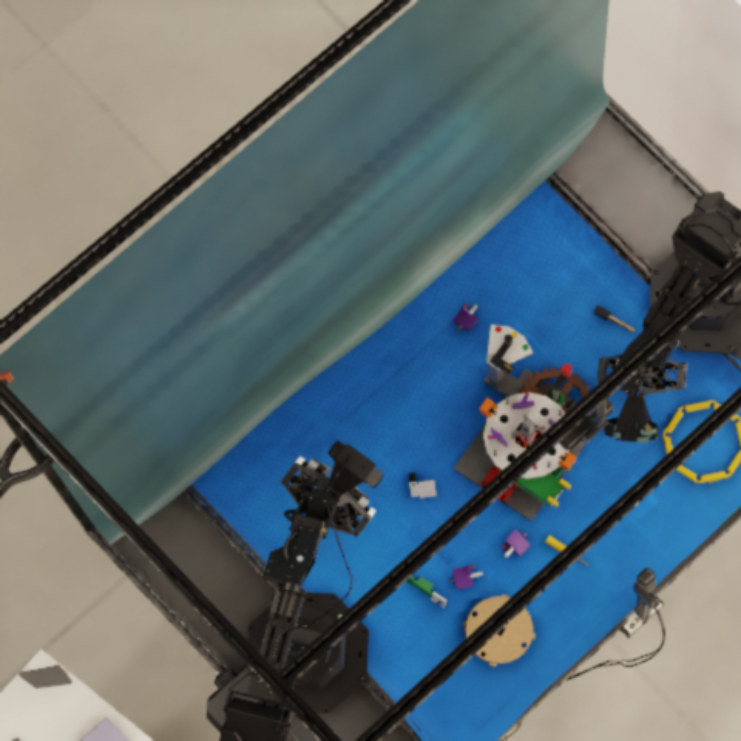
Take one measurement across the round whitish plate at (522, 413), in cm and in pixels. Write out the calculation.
Actual size ≈ 13.3 cm
Opposite edges: (486, 446), (543, 395)
Apparent size = √((543 − 486)² + (446 − 395)²) = 76 px
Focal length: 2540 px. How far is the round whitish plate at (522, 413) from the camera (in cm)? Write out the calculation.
Distance = focal length × actual size / apparent size = 2540 × 13.3 / 76 = 444.5 cm
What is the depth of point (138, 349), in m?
3.787
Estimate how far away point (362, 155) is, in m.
3.877
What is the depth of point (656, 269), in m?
4.497
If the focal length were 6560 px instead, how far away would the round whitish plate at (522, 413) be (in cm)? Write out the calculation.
Distance = focal length × actual size / apparent size = 6560 × 13.3 / 76 = 1148.0 cm
